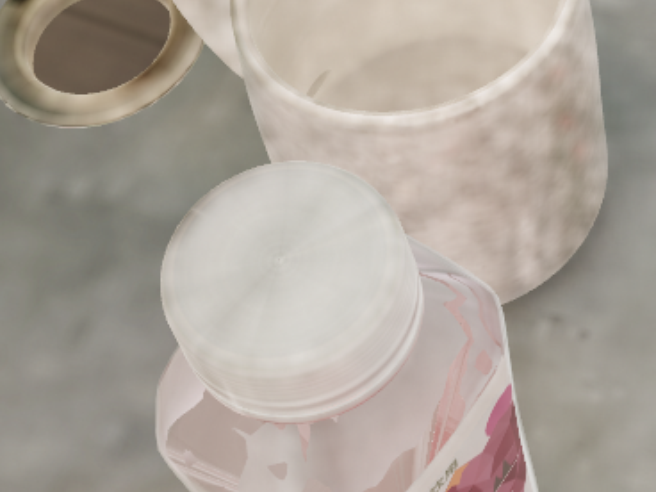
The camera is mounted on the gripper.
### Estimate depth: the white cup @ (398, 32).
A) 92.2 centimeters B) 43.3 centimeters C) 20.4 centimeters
B)

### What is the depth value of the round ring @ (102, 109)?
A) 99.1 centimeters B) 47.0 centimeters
B)

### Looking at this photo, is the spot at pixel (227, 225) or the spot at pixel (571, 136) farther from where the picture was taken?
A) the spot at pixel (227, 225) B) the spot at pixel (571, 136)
B)

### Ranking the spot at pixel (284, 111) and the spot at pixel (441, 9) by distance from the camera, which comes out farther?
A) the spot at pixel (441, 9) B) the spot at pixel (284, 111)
A)

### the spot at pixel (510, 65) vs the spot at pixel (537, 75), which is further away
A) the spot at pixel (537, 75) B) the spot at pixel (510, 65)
B)

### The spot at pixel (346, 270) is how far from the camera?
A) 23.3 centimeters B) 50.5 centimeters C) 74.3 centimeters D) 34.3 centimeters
A)

